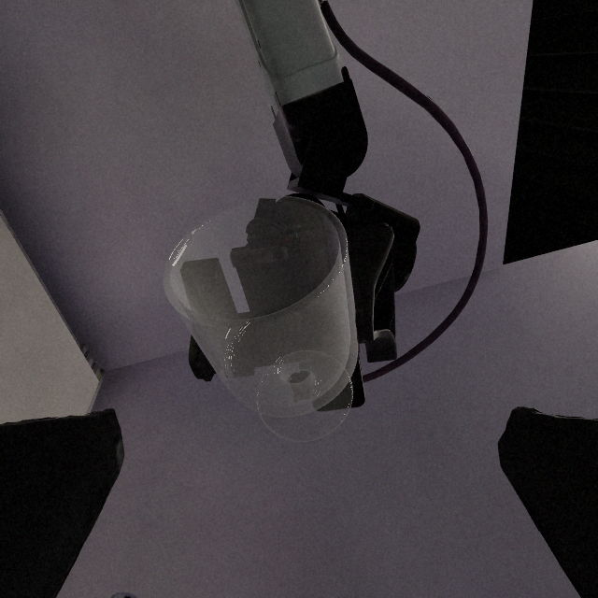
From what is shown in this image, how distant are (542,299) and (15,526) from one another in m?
0.894

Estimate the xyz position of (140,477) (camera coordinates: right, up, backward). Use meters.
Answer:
(-0.240, -0.271, -0.571)

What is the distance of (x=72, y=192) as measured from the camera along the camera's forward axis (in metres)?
0.646

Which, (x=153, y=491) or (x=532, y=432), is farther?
(x=153, y=491)

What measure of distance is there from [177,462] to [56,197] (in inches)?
19.15

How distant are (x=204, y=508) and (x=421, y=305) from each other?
575 millimetres

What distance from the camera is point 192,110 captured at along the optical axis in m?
0.623

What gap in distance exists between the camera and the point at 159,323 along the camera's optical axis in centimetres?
79.4

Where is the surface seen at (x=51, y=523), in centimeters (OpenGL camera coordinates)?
(-4.1, -3.7, -6.2)

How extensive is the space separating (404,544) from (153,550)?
30.8 cm

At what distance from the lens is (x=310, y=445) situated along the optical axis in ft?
1.861

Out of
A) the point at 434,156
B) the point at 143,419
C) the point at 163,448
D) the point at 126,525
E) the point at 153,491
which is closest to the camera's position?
the point at 126,525

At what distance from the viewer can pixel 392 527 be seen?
17.66 inches

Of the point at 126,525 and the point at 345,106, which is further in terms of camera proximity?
the point at 126,525

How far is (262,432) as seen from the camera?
60.4 centimetres

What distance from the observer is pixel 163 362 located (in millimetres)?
813

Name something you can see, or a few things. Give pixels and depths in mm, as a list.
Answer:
- clear wine glass [269, 277]: 191 mm

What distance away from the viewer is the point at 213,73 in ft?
1.984
